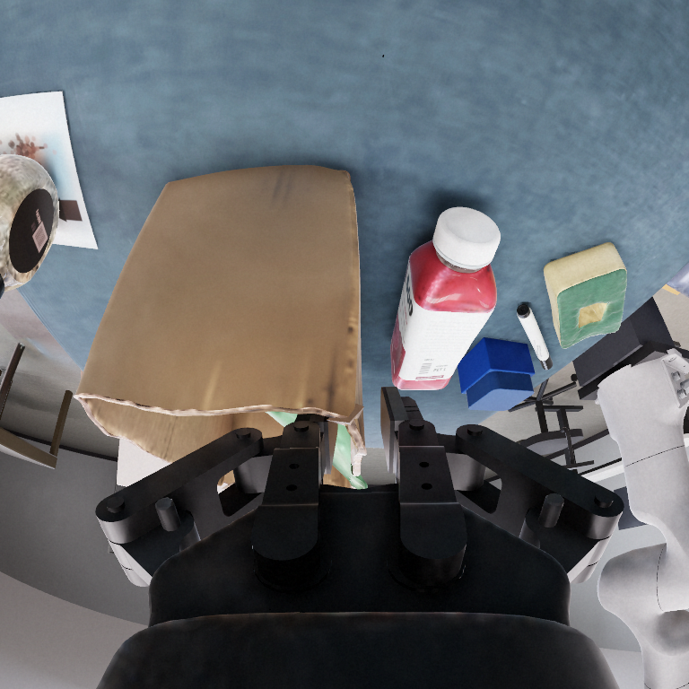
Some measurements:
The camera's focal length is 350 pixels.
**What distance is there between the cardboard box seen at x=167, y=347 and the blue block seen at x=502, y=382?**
31.9 centimetres

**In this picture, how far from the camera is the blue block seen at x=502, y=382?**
34.0 centimetres

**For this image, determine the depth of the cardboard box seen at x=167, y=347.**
12.5 centimetres

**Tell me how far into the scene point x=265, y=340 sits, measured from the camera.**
13.0 centimetres

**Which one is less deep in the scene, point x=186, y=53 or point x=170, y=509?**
point x=170, y=509

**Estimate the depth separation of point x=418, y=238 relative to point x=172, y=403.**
13.6 centimetres

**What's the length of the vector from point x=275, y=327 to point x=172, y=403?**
4.8 centimetres

